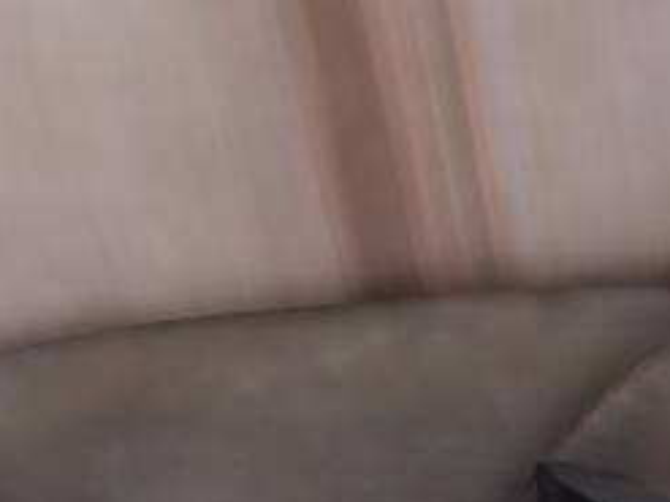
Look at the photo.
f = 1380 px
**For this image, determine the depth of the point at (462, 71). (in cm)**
roughly 18.3 cm

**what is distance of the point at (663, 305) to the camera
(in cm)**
roughly 19.6 cm

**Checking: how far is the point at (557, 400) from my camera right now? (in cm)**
roughly 18.9 cm

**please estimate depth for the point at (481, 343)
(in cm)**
roughly 19.2 cm

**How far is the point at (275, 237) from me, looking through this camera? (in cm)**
roughly 19.3 cm

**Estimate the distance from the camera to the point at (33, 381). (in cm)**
roughly 19.3 cm

